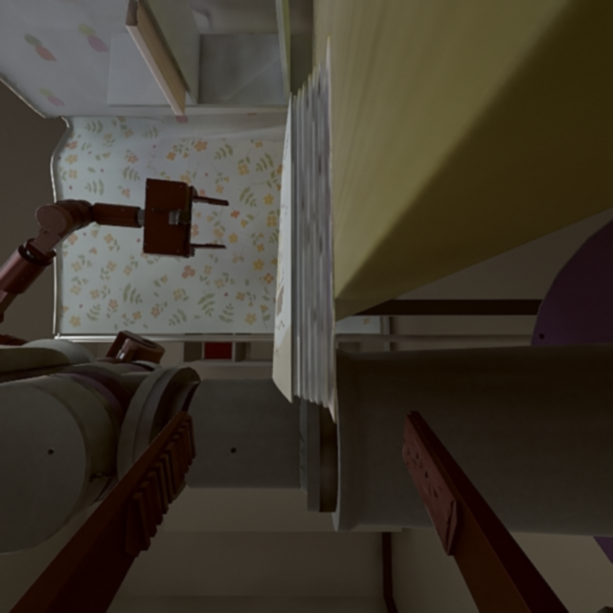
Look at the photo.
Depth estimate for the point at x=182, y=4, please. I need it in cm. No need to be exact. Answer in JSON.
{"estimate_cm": 48}
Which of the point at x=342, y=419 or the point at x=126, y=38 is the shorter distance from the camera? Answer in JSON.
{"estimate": "point at x=342, y=419"}
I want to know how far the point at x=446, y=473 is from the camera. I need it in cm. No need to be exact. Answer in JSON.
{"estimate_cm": 9}
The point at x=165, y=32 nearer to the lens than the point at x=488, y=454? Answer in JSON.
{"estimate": false}
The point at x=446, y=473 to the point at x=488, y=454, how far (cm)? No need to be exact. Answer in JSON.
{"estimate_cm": 15}
